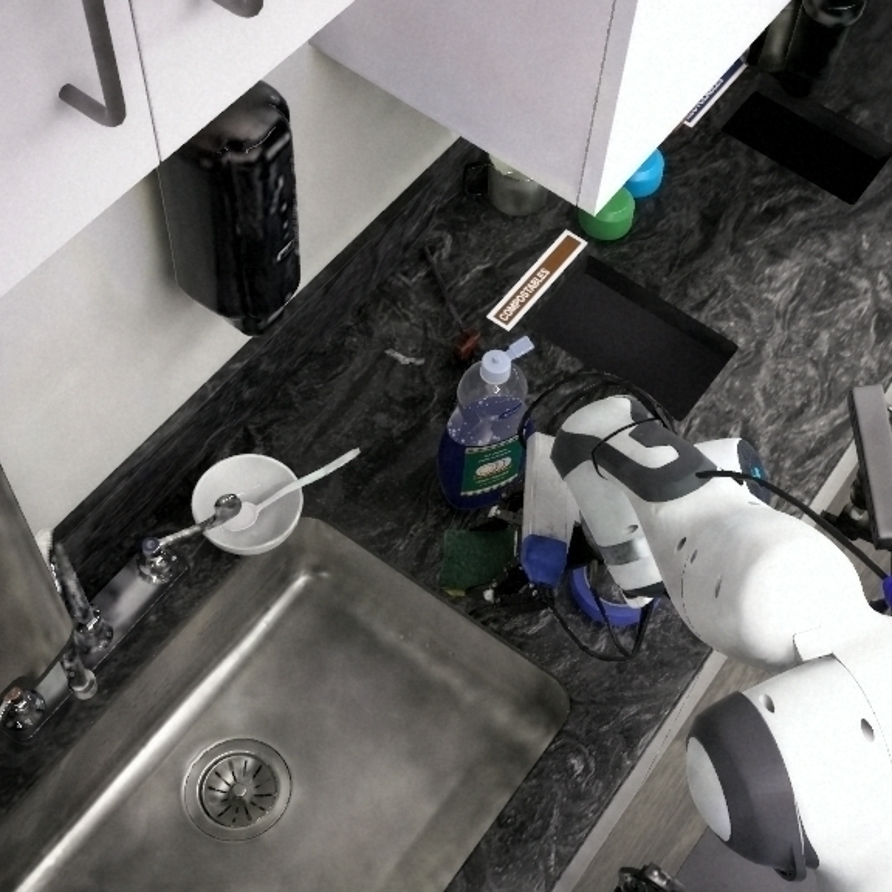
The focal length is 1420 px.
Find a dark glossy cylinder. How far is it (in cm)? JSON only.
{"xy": [829, 17], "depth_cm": 190.0}
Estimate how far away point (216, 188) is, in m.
1.174
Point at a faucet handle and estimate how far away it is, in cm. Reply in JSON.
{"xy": [225, 502], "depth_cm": 148.6}
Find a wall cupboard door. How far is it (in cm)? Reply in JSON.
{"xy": [685, 39], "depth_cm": 123.2}
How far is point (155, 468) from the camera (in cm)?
153.4
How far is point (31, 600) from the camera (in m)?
1.059
